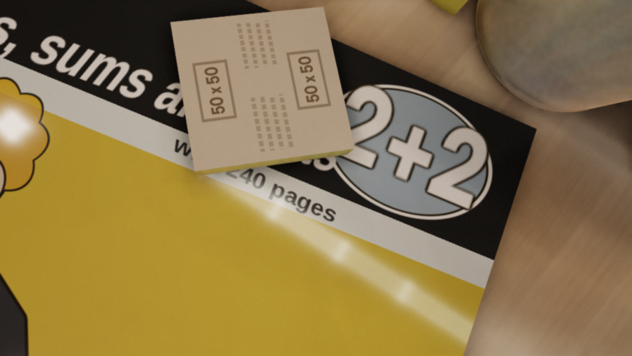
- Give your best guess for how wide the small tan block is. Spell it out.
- five centimetres
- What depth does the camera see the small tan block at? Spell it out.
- fourteen centimetres
